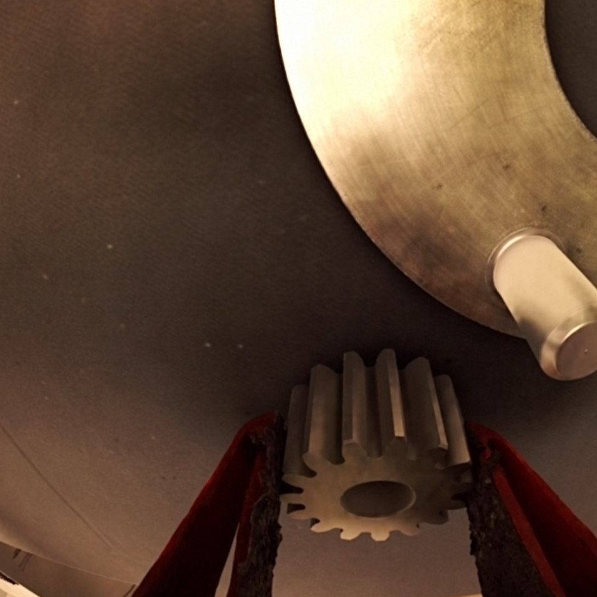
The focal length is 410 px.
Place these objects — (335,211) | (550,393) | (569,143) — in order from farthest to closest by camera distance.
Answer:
(550,393)
(335,211)
(569,143)

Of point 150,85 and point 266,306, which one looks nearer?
point 150,85

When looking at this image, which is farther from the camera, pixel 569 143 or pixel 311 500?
pixel 311 500

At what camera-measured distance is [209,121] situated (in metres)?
0.070

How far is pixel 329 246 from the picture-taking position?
8.1 cm

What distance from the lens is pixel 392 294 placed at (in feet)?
0.281

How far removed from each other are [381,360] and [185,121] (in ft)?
0.205

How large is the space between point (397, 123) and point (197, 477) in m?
0.126

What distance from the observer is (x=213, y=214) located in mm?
80

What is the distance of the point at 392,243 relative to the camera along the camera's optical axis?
71 mm

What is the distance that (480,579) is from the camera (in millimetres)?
60

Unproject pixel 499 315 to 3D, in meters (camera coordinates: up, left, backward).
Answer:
(-0.004, -0.040, -0.076)

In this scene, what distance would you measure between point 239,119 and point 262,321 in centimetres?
4.4

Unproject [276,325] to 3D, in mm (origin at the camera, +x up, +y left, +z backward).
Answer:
(-6, 5, -93)

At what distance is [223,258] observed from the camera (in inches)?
3.35

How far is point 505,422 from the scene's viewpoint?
104 mm
